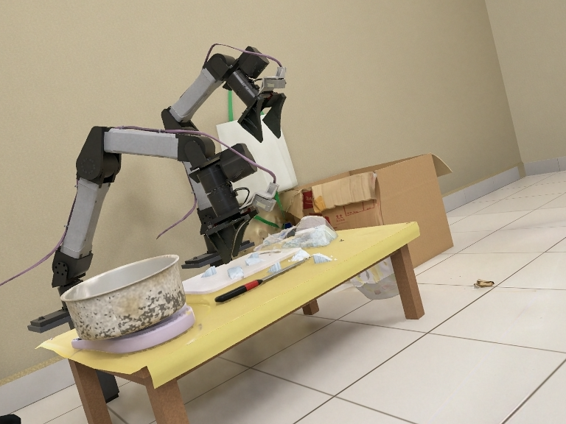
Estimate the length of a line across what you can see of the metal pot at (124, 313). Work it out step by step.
Physical size ≈ 17.8 cm
Edge pixels: (71, 319), (181, 279)
Apparent size = √((181 − 71)² + (319 − 279)²) = 117 px
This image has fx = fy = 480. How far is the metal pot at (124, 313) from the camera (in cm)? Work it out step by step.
Distance = focal length × physical size / apparent size = 480 × 17.8 / 117 = 73.0 cm
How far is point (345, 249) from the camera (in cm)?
108.4
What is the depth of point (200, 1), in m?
1.783
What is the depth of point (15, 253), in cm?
136.4
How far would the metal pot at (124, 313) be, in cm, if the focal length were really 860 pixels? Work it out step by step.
Distance = focal length × physical size / apparent size = 860 × 17.8 / 117 = 130.8 cm
